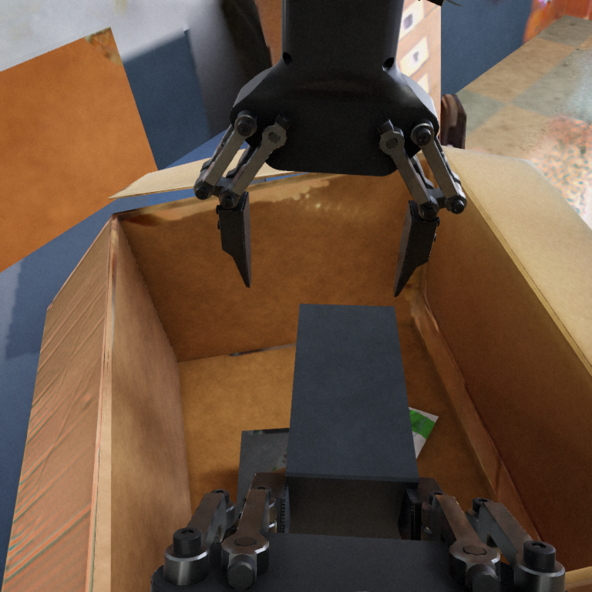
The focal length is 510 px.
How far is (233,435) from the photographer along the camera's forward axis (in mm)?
634

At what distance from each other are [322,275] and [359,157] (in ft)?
1.277

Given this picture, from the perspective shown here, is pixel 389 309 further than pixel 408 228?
No

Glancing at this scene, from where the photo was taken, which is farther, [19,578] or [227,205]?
[19,578]

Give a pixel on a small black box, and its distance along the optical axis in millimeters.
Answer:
(369, 442), 188 millimeters

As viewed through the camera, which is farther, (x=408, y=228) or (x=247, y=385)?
(x=247, y=385)

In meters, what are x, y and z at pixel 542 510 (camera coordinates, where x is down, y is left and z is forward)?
(0.188, -0.216, 0.449)

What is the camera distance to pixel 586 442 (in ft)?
1.187

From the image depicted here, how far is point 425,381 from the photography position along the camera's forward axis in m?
0.664

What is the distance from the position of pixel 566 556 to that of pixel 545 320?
0.668ft

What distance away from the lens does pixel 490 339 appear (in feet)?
1.583

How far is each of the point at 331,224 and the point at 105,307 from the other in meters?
0.257

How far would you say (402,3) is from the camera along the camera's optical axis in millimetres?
197

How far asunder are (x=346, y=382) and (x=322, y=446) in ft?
0.107

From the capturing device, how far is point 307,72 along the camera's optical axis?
204 mm

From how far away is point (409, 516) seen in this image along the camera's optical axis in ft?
0.554

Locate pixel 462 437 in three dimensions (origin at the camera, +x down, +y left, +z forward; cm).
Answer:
(16.9, -19.8, 61.0)

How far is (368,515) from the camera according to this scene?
19.2 cm
